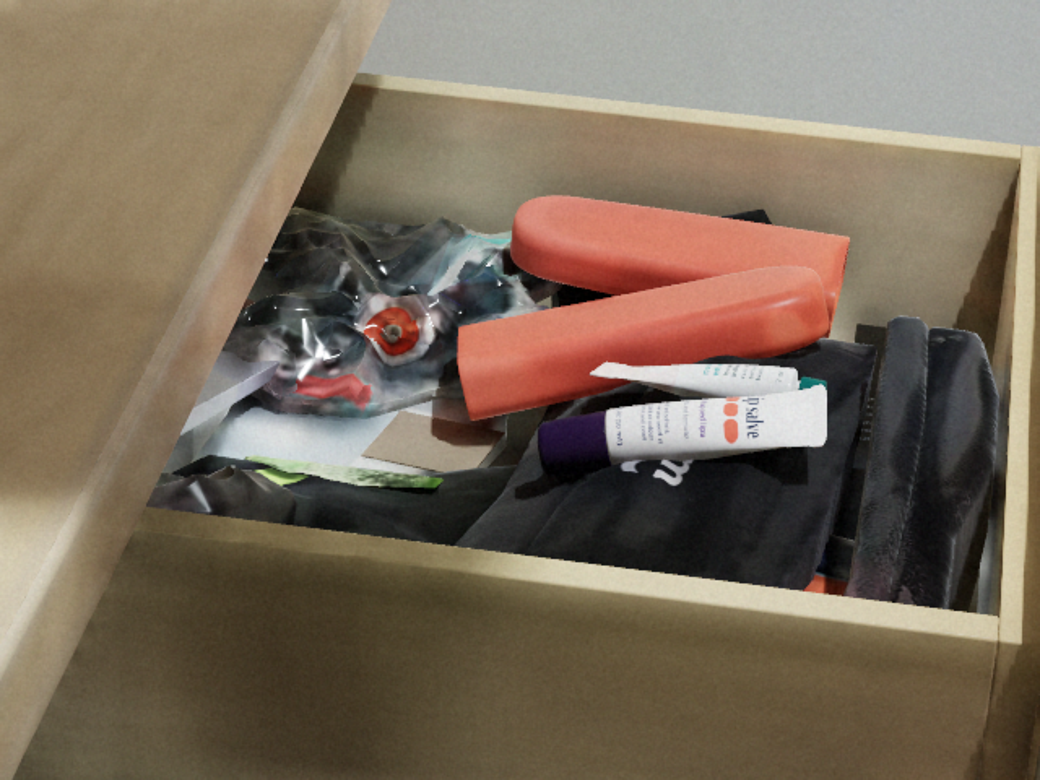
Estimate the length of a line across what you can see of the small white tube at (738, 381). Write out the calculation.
True size ≈ 5.0 cm
Edge pixels: (630, 380), (799, 382)
Apparent size = √((799 - 630)² + (382 - 380)²) = 169 px
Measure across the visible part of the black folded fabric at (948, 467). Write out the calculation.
True size ≈ 3.5 cm
Edge pixels: (867, 455), (994, 474)
Apparent size = √((994 - 867)² + (474 - 455)²) = 128 px
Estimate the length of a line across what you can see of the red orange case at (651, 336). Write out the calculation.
True size ≈ 11.5 cm
Edge pixels: (460, 374), (825, 302)
Apparent size = √((825 - 460)² + (374 - 302)²) = 372 px
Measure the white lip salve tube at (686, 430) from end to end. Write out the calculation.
True size ≈ 6.3 cm
Edge pixels: (606, 439), (826, 415)
Apparent size = √((826 - 606)² + (439 - 415)²) = 221 px
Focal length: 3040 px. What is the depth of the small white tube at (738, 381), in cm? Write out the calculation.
Depth = focal length · true size / apparent size = 3040 · 5.0 / 169 = 89.9 cm
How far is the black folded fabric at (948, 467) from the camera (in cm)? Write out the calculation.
Depth = focal length · true size / apparent size = 3040 · 3.5 / 128 = 83.1 cm
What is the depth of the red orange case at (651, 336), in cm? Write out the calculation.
Depth = focal length · true size / apparent size = 3040 · 11.5 / 372 = 94.0 cm
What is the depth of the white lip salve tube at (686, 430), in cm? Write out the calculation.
Depth = focal length · true size / apparent size = 3040 · 6.3 / 221 = 86.7 cm
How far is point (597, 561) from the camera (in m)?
0.830
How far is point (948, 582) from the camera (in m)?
0.798
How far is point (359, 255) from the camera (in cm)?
103.4
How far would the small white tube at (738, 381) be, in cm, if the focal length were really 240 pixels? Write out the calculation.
Depth = focal length · true size / apparent size = 240 · 5.0 / 169 = 7.1 cm
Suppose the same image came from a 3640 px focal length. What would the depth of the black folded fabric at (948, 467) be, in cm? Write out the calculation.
Depth = focal length · true size / apparent size = 3640 · 3.5 / 128 = 99.5 cm
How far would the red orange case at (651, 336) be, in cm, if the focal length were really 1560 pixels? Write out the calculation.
Depth = focal length · true size / apparent size = 1560 · 11.5 / 372 = 48.2 cm
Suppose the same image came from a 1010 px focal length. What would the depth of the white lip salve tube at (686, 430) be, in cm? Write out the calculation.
Depth = focal length · true size / apparent size = 1010 · 6.3 / 221 = 28.8 cm
